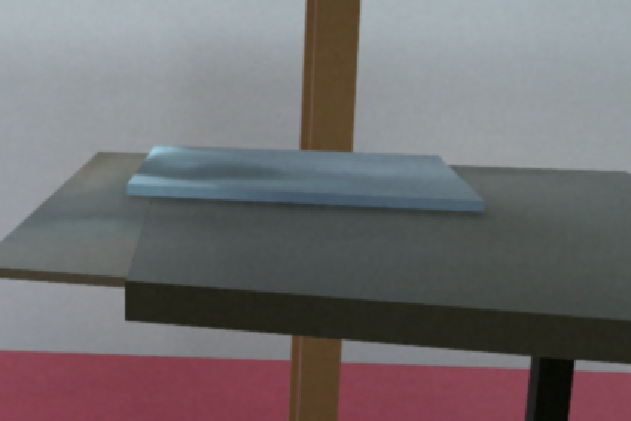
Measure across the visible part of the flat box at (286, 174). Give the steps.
Actual span ≈ 23.3 cm
Edges: (138, 168), (466, 183)
Apparent span = √((466 - 138)² + (183 - 168)²) = 328 px
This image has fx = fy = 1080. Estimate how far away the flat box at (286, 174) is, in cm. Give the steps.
Distance = focal length · actual span / apparent span = 1080 · 23.3 / 328 = 76.7 cm
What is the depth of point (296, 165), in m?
0.816
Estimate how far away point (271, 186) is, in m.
0.712
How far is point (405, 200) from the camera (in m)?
0.687
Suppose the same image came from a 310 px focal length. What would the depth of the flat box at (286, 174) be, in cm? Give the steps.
Distance = focal length · actual span / apparent span = 310 · 23.3 / 328 = 22.0 cm
